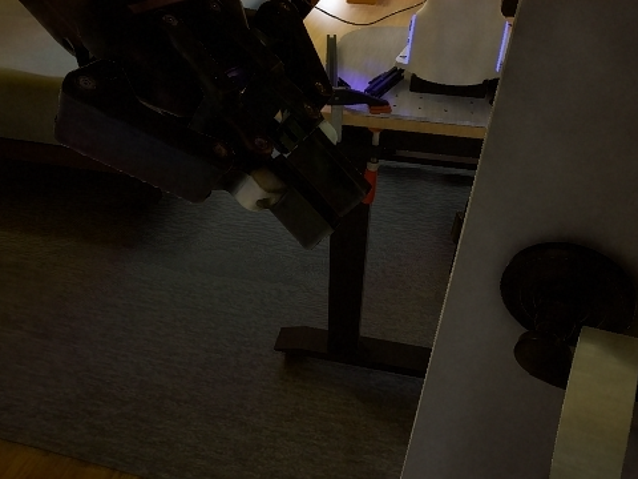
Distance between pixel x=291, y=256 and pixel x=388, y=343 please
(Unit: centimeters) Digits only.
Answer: 52
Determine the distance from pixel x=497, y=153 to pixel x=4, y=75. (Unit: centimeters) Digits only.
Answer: 171
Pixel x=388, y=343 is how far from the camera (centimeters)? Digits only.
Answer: 125
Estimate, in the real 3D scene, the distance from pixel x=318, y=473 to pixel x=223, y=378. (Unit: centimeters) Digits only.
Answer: 35
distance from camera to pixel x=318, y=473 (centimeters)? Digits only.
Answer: 107
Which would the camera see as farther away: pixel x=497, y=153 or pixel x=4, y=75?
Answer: pixel x=4, y=75
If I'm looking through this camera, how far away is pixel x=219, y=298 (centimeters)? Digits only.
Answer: 148
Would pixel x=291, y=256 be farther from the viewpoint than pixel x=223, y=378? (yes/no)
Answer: yes
